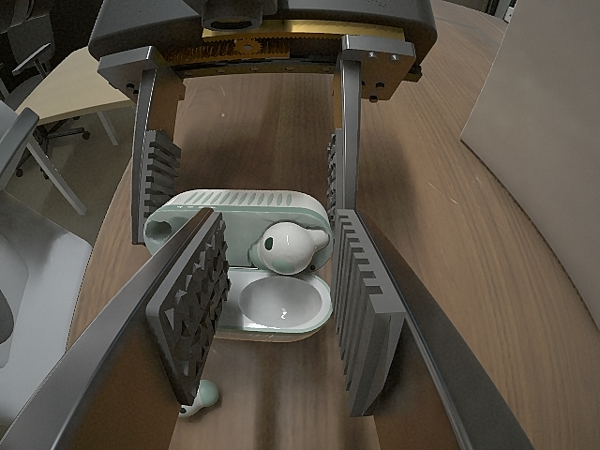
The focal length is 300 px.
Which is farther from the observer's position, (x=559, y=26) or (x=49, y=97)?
(x=49, y=97)

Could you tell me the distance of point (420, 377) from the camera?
27mm

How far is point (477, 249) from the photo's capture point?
0.15m

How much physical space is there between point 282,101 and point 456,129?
14.6cm

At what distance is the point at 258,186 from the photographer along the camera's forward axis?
0.18m

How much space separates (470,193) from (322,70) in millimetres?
130

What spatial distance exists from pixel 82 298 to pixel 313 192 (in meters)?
0.15

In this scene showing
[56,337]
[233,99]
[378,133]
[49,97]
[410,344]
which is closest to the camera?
[410,344]

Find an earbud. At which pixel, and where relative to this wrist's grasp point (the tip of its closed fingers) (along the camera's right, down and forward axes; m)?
(292,251), offset (0.002, 0.000, 0.003)

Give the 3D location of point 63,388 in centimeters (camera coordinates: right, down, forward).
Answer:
(-2.3, 1.6, 1.9)

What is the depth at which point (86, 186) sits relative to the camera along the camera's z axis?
130.6 centimetres

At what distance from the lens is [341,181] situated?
0.296 ft

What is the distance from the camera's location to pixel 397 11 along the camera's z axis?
0.08 m

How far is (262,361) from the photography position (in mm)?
122

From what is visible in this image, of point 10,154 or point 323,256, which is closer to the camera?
point 323,256

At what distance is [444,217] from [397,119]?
0.10 m

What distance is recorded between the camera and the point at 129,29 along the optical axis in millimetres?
82

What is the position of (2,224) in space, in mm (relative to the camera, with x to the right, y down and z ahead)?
(-396, -1, 253)
